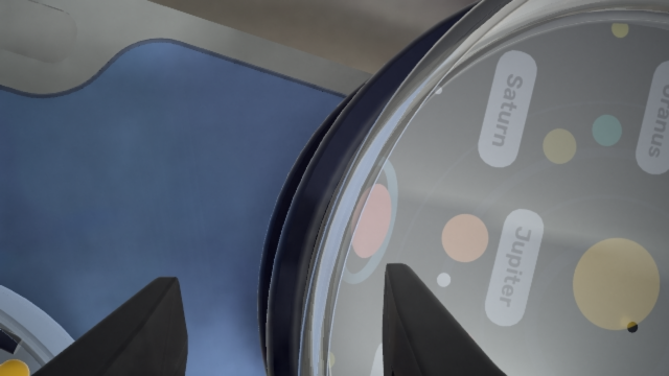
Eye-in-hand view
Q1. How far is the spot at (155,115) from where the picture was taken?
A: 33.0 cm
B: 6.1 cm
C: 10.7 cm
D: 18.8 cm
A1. D: 18.8 cm

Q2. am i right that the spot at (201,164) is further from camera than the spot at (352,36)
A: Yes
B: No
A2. B: No

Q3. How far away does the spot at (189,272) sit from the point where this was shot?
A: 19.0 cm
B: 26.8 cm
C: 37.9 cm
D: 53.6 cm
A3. A: 19.0 cm

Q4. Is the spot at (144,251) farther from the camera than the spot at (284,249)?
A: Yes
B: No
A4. A: Yes

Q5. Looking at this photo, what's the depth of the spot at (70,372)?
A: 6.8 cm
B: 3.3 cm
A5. A: 6.8 cm

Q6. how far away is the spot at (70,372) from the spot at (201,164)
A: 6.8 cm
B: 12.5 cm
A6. B: 12.5 cm

